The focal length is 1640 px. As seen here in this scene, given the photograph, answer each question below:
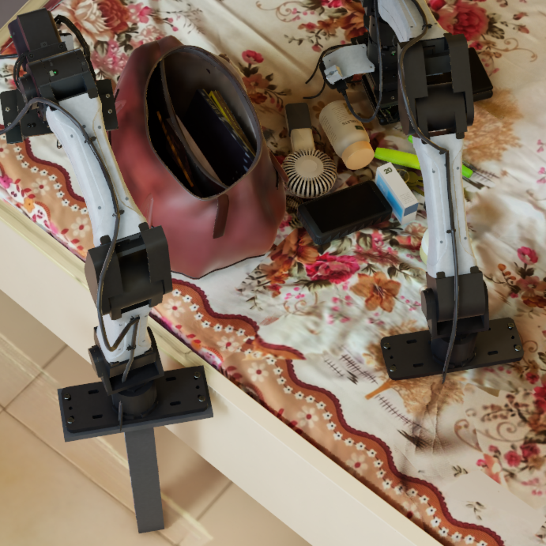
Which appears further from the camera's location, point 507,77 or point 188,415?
point 507,77

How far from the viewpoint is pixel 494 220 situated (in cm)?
250.7

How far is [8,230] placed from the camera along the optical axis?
2.490 m

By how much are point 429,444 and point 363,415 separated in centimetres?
10.1

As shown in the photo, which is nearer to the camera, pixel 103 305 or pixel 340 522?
pixel 103 305

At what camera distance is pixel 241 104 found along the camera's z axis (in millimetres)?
2428

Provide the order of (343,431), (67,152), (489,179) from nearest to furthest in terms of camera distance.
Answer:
(67,152)
(343,431)
(489,179)

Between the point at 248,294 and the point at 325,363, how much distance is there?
0.159 meters

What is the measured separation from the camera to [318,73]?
104.23 inches

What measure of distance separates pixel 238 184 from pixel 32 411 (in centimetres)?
68.2

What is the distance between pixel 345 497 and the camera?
88.32 inches

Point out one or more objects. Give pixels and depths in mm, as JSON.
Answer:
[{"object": "supplement bottle", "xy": [348, 130], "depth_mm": 2513}, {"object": "black power bank", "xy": [326, 223], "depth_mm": 2446}, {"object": "small handheld fan", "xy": [305, 171], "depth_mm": 2492}]

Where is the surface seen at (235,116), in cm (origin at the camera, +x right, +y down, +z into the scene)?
(-5.7, -23.4, 245.9)

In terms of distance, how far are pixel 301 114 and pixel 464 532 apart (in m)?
0.732

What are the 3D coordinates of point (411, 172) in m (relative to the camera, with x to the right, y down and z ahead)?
(0.213, -0.155, 2.531)

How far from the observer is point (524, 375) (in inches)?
92.90

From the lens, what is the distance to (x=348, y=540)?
2340mm

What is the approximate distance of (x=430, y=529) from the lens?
221.8cm
